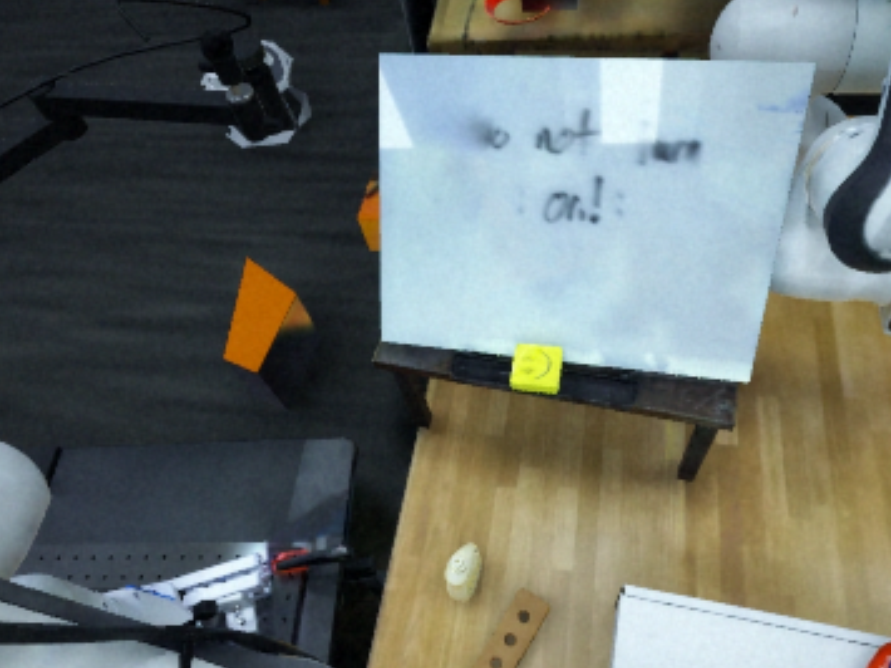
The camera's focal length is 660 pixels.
To pick up the whiteboard, how wide is it across?
Answer:
roughly 15.7in
From the camera's point of view, which is nearer: the brown wooden block located at 530,629 or the whiteboard?
Answer:
the whiteboard
Set the gripper width for the yellow block located at 540,370: how wide is it?
Answer:
roughly 2.1in
